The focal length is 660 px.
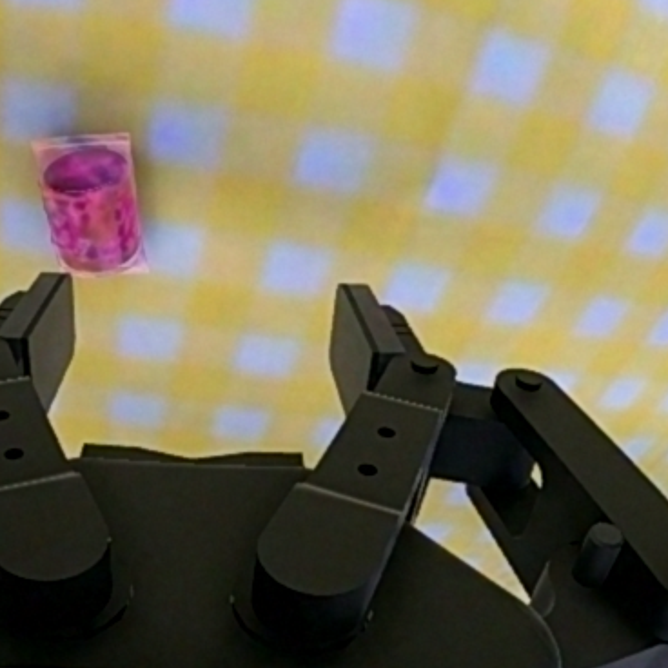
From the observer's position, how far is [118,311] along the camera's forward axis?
28.0cm

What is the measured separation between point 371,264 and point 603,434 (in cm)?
18.7

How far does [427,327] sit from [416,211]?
2.66 inches

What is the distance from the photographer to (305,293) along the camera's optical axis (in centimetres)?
28.6

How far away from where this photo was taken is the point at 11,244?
24.6 centimetres

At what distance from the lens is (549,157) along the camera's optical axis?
0.254 metres

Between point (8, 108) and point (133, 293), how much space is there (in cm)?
9.8

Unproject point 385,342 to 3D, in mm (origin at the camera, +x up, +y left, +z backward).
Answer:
(-2, -10, -126)

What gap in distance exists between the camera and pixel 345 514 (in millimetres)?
69

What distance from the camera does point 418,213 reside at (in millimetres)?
264

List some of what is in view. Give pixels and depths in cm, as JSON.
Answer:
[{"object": "pink wrapped candy", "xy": [102, 222], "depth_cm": 21.1}]

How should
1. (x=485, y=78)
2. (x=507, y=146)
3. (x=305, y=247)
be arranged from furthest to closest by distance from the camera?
1. (x=305, y=247)
2. (x=507, y=146)
3. (x=485, y=78)

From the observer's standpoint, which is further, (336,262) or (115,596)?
(336,262)

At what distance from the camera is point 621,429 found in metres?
0.406

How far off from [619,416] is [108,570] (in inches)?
15.49

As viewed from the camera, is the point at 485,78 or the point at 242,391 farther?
the point at 242,391

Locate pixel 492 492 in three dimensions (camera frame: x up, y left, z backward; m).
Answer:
(-0.029, -0.030, -0.117)

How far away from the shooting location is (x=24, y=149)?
0.714 feet
